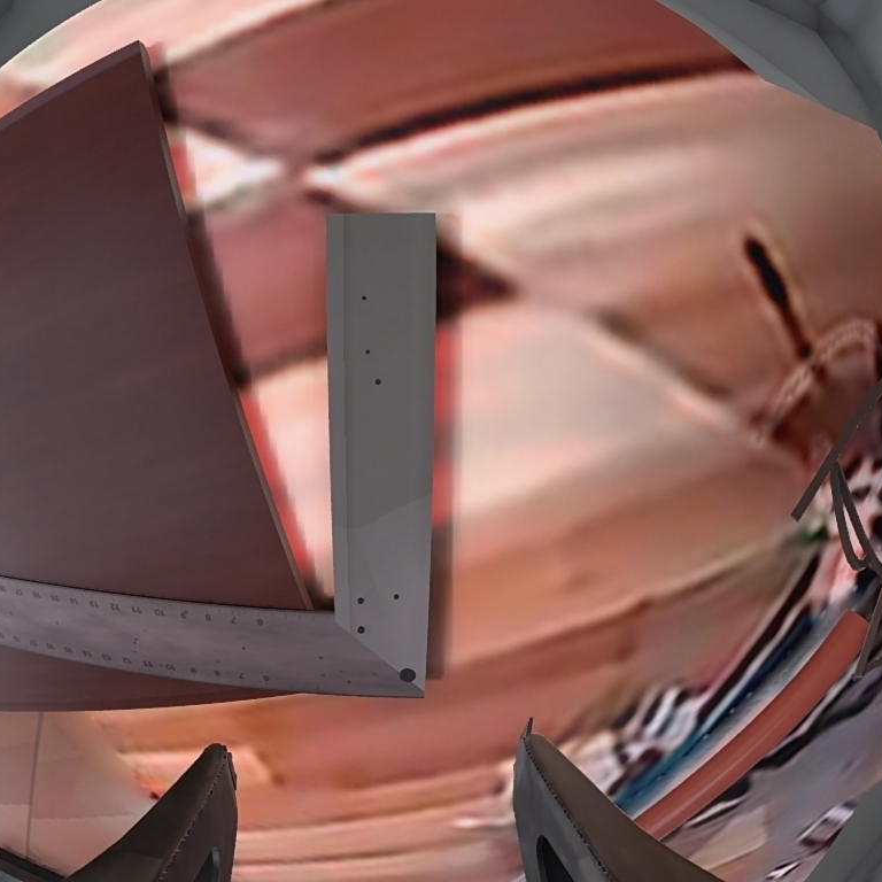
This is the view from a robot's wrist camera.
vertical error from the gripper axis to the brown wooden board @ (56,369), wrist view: up: 5.4cm
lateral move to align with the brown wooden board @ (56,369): left: 11.2cm
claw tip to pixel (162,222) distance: 16.3cm
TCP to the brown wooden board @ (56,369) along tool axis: 10.8cm
